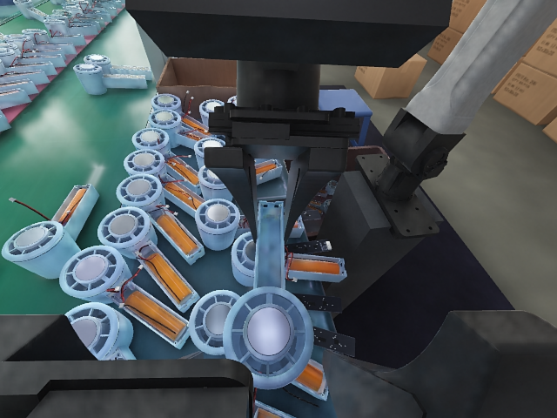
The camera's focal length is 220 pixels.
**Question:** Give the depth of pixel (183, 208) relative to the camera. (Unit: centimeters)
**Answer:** 36.2 cm, roughly.

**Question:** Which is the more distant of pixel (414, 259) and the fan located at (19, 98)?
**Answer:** Pixel (414, 259) sits farther back.

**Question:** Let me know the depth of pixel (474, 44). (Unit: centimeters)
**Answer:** 23.8 cm or so.

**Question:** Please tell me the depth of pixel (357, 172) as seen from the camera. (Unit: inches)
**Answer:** 18.3 in, roughly.

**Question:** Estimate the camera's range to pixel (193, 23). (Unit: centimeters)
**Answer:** It's about 6.6 cm away.

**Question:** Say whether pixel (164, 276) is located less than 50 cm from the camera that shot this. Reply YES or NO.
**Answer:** YES

